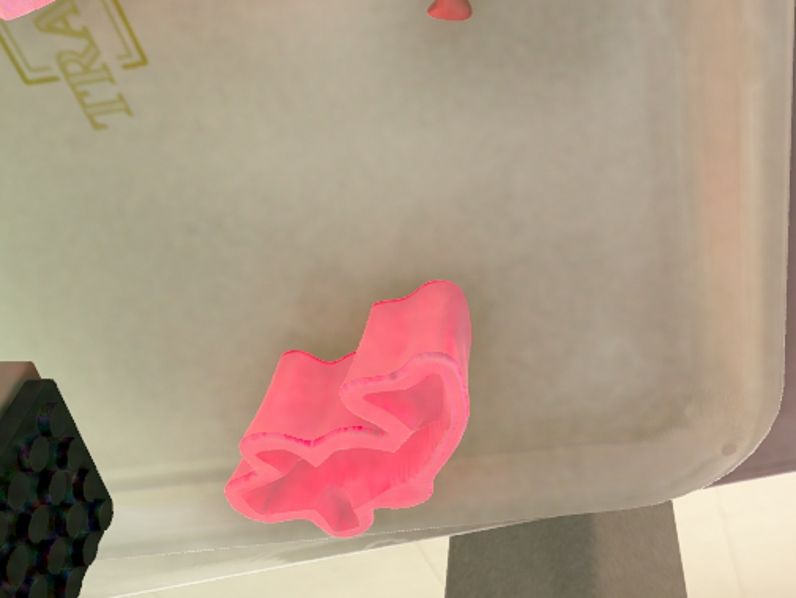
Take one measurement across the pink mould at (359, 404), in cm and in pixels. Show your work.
True span ~ 5.0 cm
Edge pixels: (277, 365), (453, 449)
Span in pixels = sqrt((453 - 277)**2 + (449 - 365)**2) = 195 px
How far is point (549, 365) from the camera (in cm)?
22.1
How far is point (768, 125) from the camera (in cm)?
16.3
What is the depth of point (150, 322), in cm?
21.2
